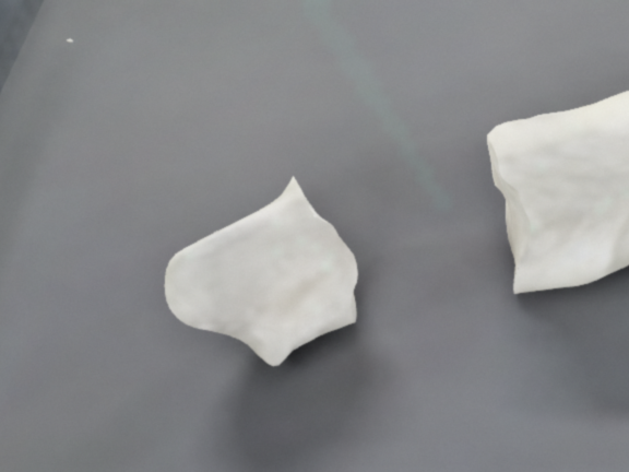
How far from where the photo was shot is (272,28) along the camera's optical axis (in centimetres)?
23.2

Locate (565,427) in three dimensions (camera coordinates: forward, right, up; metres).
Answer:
(0.143, 0.043, -0.033)

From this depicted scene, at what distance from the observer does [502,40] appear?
0.203 metres

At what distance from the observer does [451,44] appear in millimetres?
208

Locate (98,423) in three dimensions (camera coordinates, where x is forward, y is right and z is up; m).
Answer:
(0.171, -0.043, -0.037)

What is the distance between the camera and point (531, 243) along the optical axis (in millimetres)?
149

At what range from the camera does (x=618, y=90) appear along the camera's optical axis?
0.184m

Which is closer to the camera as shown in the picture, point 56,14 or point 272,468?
point 272,468

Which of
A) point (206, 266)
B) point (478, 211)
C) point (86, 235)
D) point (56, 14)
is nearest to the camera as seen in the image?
point (206, 266)

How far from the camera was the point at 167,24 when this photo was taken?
9.71 inches

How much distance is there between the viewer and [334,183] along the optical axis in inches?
7.54

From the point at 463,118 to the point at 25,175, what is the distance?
0.114 m

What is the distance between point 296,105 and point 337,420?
86 millimetres

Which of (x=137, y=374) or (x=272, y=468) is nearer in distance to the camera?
(x=272, y=468)

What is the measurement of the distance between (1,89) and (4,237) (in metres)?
0.059

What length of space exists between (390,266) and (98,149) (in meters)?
0.091

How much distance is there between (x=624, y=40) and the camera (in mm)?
192

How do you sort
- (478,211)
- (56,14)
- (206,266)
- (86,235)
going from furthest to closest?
(56,14) → (86,235) → (478,211) → (206,266)

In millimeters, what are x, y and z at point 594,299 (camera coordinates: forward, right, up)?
(155, 52, -12)

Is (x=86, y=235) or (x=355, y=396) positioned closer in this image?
(x=355, y=396)

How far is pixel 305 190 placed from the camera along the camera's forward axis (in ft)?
0.632

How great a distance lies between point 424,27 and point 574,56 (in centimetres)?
4.0

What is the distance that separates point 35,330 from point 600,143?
128 millimetres
